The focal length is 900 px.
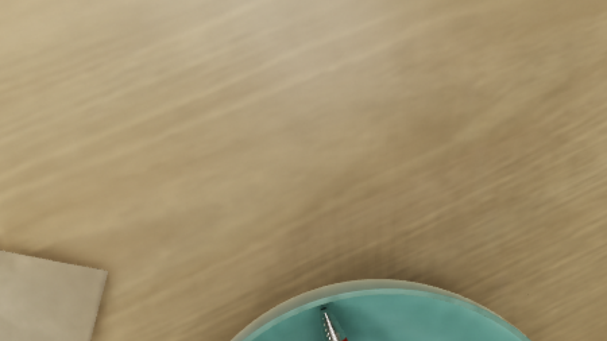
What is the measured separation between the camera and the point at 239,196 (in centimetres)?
39.9

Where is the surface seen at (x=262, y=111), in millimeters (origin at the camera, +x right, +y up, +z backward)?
(-18, 26, -394)

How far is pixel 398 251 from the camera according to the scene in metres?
0.411

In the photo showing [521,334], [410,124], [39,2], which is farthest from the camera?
[410,124]

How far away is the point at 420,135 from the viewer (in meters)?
0.403

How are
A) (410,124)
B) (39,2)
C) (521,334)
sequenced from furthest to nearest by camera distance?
(410,124) → (39,2) → (521,334)

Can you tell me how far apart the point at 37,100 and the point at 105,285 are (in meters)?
0.086

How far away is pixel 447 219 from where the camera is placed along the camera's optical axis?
410mm

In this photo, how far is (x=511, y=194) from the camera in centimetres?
41.2

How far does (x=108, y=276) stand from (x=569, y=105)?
222mm

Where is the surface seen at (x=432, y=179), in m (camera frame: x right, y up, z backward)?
(0.059, -0.004, -0.407)

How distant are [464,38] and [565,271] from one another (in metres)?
0.121

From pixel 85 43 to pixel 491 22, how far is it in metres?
0.178

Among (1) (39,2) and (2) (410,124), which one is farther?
(2) (410,124)

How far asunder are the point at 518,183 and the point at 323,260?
0.097 meters

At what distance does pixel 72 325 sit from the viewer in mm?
399

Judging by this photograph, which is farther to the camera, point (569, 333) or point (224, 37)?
point (569, 333)

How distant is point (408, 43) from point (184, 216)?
0.125 metres

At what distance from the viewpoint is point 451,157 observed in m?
0.406

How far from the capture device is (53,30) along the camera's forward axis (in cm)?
37.9

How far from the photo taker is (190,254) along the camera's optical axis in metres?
0.401

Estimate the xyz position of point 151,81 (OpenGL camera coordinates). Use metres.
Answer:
(-0.065, 0.038, -0.387)
